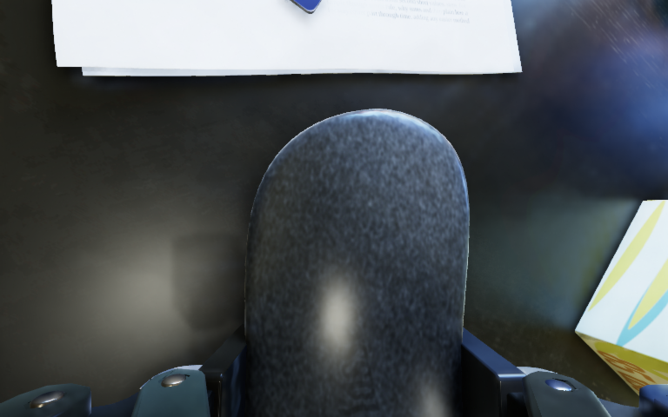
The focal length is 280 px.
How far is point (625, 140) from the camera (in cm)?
19.9
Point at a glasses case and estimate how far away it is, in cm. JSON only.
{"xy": [323, 303], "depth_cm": 8.0}
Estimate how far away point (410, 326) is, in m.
0.081
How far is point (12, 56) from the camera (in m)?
0.106
